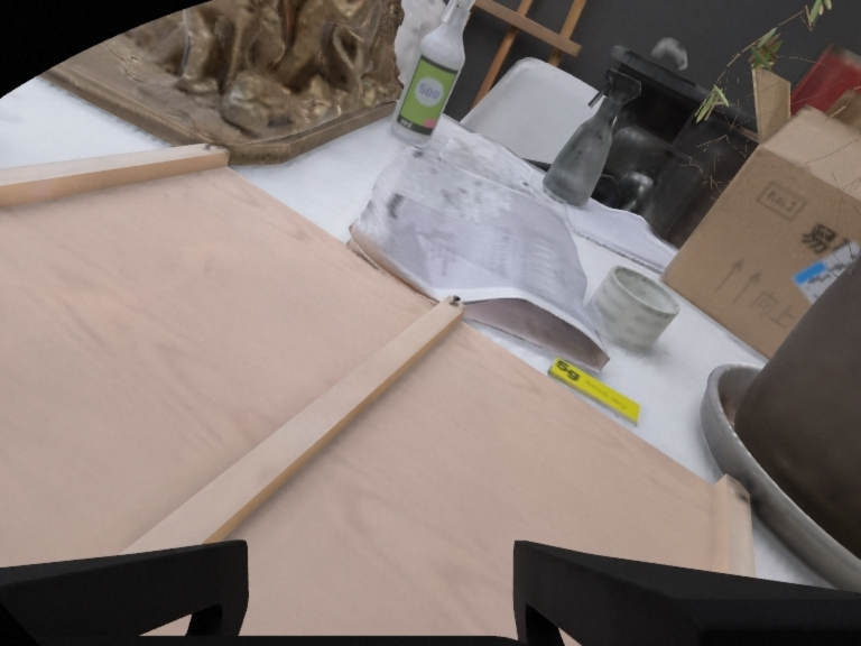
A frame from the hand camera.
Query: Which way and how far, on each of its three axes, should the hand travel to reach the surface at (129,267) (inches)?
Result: Left 7.7 inches, up 2.8 inches and forward 10.8 inches
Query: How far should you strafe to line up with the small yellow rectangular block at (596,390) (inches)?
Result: Right 6.2 inches
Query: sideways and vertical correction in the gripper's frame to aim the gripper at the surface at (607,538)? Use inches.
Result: Right 4.9 inches and down 4.1 inches
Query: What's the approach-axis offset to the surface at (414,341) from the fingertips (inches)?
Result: 12.2 inches
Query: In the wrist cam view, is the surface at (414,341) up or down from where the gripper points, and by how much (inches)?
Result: Up 0.7 inches
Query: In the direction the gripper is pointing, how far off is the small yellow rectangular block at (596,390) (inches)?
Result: 15.1 inches
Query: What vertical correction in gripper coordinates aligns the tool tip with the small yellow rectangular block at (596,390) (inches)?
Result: Down 1.4 inches
